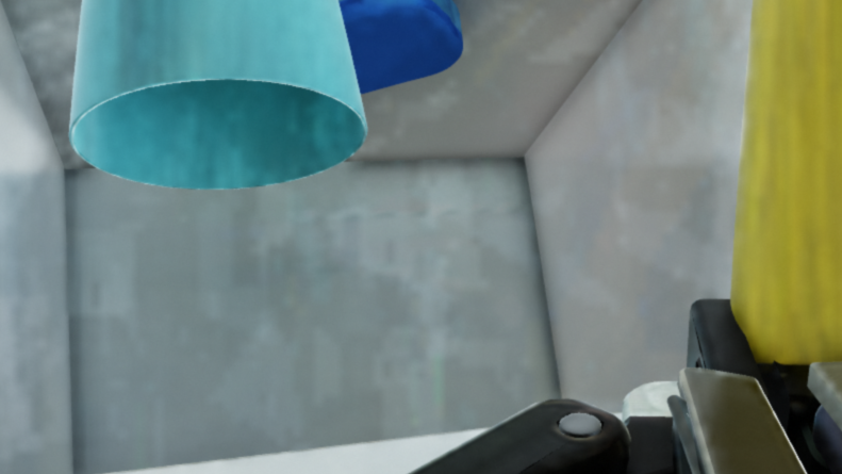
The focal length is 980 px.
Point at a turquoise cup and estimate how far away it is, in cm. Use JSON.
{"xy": [162, 60], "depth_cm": 23.7}
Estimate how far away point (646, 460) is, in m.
0.12
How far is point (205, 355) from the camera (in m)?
0.48
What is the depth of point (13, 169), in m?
0.34
